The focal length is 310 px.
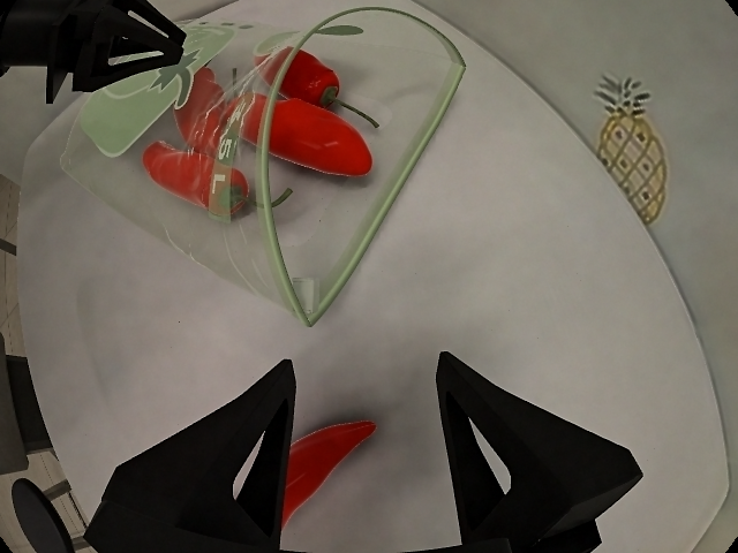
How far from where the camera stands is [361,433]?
15.2 cm

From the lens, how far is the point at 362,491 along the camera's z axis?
6.44 inches

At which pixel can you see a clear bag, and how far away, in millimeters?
(172,156), 159 millimeters

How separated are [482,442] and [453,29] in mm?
420

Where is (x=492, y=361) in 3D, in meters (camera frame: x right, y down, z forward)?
(0.081, 0.055, 0.187)

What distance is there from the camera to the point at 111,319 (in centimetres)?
18.6

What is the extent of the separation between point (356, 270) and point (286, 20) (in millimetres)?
335

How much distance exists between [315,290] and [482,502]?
0.368 feet

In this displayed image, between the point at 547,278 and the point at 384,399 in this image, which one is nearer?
the point at 384,399

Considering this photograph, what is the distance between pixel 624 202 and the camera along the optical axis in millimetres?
225

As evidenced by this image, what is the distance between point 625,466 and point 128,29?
29.3cm

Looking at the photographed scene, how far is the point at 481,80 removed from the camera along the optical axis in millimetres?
255

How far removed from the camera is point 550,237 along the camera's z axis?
0.692 ft

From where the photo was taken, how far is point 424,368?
0.185 metres

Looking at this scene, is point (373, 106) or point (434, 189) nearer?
point (434, 189)

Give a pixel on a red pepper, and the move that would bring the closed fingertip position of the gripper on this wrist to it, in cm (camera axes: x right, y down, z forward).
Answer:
(310, 146), offset (-3.5, -11.5, 6.8)

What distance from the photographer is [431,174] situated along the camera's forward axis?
221 mm

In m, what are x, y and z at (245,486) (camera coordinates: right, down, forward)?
(-0.040, 0.067, 0.078)
